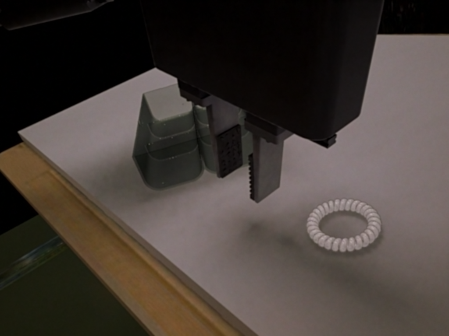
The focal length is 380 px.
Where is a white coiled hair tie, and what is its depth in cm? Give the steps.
Position in the image: (363, 211)
Edges: (306, 227), (381, 222)
Apparent span = sqrt((381 - 306)^2 + (227 - 222)^2) = 75 px
Actual span ≈ 5.1 cm
Depth = focal length * actual span / apparent span = 380 * 5.1 / 75 = 25.8 cm
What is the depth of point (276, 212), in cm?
30.5
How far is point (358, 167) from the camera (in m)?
0.329
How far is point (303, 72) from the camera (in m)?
0.163
